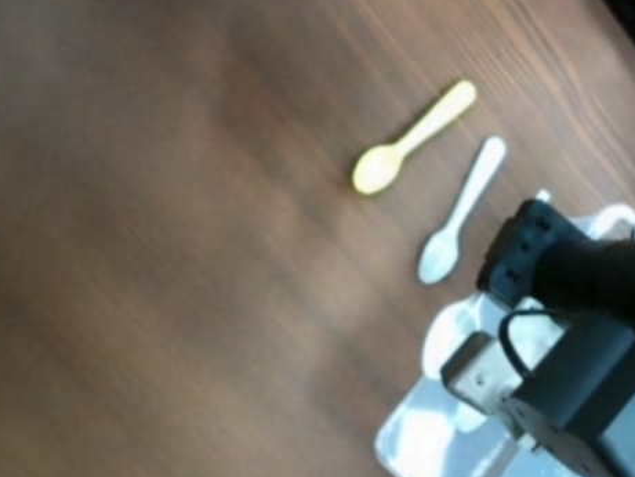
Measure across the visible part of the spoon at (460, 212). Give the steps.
Actual size ~ 15.8 cm
Edges: (425, 283), (498, 138)
Size in the image = sqrt((498 - 425)**2 + (283 - 138)**2) = 162 px
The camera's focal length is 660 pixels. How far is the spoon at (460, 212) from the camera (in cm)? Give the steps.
Distance from the camera = focal length * actual size / size in the image = 660 * 15.8 / 162 = 64.4 cm
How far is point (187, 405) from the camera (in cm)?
53.2
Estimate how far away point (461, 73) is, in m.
0.643
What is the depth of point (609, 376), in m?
0.295
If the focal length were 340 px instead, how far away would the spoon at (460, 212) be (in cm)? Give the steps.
Distance from the camera = focal length * actual size / size in the image = 340 * 15.8 / 162 = 33.2 cm
